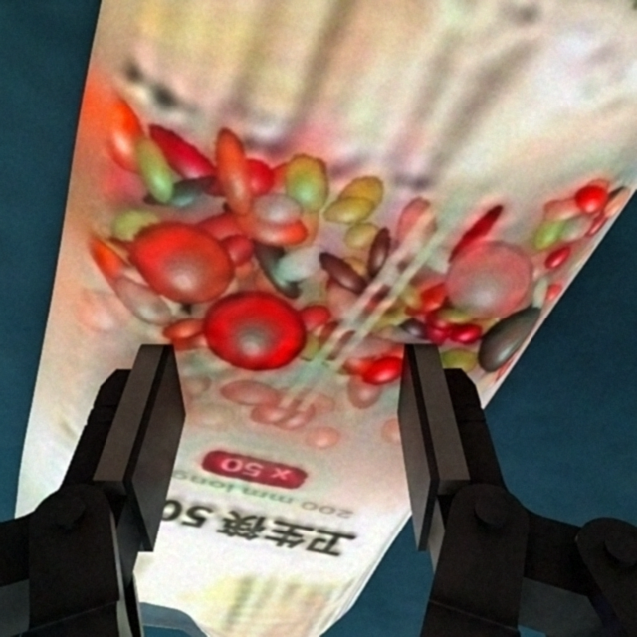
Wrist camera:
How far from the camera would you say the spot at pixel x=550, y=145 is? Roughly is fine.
11 cm
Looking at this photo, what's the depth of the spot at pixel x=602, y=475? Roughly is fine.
20 cm
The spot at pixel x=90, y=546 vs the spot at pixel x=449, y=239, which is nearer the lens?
the spot at pixel x=90, y=546
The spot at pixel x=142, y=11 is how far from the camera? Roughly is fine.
10 cm
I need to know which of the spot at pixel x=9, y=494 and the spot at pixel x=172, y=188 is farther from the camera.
the spot at pixel x=9, y=494
